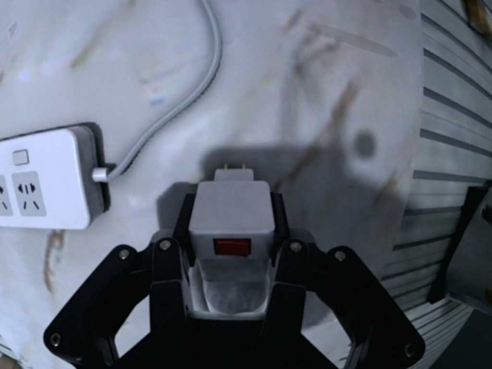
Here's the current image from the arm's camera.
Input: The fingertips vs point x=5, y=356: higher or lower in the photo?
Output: Higher.
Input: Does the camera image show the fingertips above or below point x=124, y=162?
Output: Below.
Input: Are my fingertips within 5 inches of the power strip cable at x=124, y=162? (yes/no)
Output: Yes.
